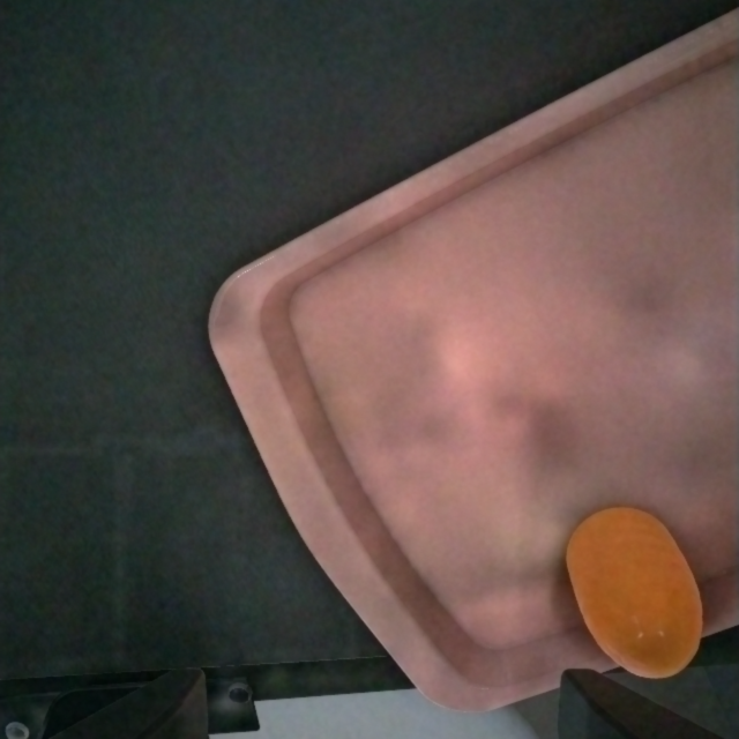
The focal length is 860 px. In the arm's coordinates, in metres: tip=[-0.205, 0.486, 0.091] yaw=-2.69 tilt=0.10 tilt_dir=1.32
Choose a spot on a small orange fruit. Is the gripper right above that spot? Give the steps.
Small orange fruit: at (647, 590)
Spot straight below the gripper: (404, 370)
Gap right in the image ~ 0.061 m
Gap up in the image ~ -0.048 m
Image right, in the arm's axes = (cos(yaw), sin(yaw)) = (cos(-2.69), sin(-2.69)) = (-0.900, -0.436)
Image up, in the arm's axes = (-sin(yaw), cos(yaw)) = (0.436, -0.900)
Move = gap right * image right + gap up * image up = 0.061 * (-0.900, -0.436) + (-0.048) * (0.436, -0.900) = (-0.076, 0.017) m
Goal = tip + move = (-0.205, 0.486) + (-0.076, 0.017) = (-0.281, 0.503) m
Distance to move = sqrt((-0.076)**2 + 0.017**2) = 0.078 m
Lined up (within 0.02 m)? 0.078 >= 0.02, so no
